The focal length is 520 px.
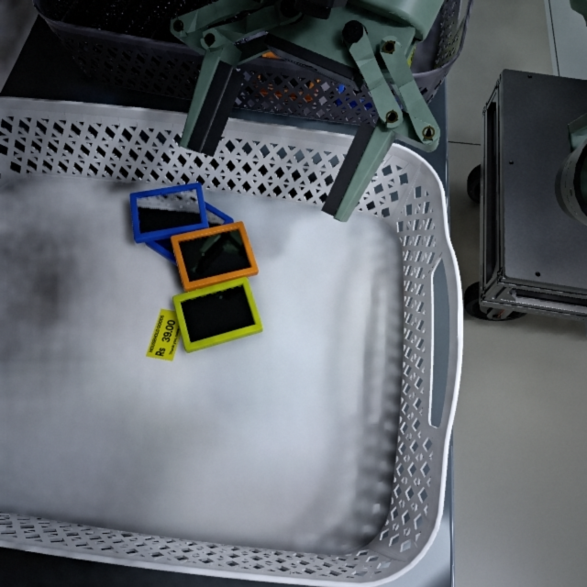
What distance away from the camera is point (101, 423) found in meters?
0.32

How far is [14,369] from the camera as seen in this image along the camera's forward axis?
336 mm

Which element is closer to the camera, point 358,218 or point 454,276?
point 454,276

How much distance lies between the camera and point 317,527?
298 mm

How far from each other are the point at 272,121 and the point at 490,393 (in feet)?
3.32

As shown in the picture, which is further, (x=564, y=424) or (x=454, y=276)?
(x=564, y=424)

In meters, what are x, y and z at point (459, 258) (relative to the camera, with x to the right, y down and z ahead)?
(0.440, -0.094, 1.392)

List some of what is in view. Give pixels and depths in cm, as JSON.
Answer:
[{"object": "white basket", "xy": [100, 371], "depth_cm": 33.6}, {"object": "small yellow mirror", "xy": [209, 315], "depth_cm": 35.0}, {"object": "small orange mirror", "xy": [210, 264], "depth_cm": 36.2}, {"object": "grey basket", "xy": [74, 51], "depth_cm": 41.8}, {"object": "small blue mirror", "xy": [158, 220], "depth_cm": 37.5}]

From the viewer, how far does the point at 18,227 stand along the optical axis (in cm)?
38.3

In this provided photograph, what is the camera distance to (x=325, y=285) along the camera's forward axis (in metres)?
0.37

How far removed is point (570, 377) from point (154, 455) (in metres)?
1.22

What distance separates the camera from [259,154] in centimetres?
36.5

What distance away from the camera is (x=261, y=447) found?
12.49 inches

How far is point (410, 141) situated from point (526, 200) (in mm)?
861

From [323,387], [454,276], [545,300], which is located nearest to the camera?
[454,276]

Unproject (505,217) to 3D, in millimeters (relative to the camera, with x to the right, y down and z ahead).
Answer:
(410, -146, 1010)

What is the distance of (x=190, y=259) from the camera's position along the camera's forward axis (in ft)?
1.19

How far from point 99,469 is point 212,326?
0.11 metres
